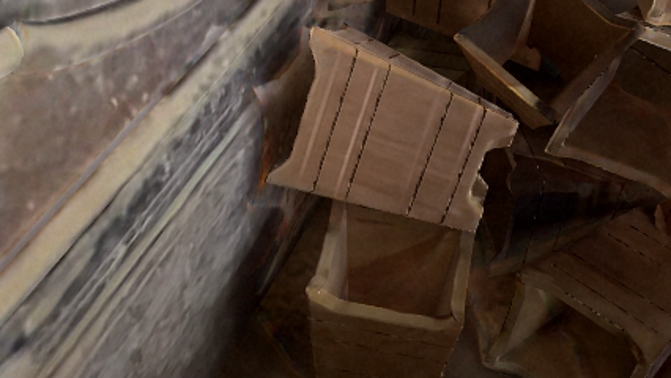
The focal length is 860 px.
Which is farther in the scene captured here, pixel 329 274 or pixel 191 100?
pixel 329 274

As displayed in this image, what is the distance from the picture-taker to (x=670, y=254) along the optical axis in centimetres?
50.1

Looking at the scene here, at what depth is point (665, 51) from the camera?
0.557 m

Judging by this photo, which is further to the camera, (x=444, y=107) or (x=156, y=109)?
(x=444, y=107)

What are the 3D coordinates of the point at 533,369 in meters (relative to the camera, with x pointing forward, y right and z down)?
(0.511, 0.115, 0.105)

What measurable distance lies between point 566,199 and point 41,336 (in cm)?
32.2

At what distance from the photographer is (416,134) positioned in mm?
431

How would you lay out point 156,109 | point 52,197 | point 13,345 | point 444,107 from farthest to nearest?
point 444,107 → point 156,109 → point 52,197 → point 13,345

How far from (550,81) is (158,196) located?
414 mm

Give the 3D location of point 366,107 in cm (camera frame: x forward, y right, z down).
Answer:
(43.0, 1.5, -4.0)

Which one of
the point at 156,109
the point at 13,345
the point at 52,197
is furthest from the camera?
the point at 156,109

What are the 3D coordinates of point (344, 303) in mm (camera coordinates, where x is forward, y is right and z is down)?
(425, 4, 56)

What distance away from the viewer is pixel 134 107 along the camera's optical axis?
0.379 metres

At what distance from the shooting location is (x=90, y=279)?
0.350 meters

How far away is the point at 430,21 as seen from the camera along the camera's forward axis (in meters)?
0.576

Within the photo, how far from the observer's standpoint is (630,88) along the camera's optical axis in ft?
1.872

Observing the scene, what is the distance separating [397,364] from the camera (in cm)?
44.8

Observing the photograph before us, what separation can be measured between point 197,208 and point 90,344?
9.1 centimetres

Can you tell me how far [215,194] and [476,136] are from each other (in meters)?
0.131

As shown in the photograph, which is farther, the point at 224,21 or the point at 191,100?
the point at 224,21

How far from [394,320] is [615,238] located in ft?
0.523

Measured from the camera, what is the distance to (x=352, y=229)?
19.01 inches

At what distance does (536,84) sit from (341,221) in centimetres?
30.1
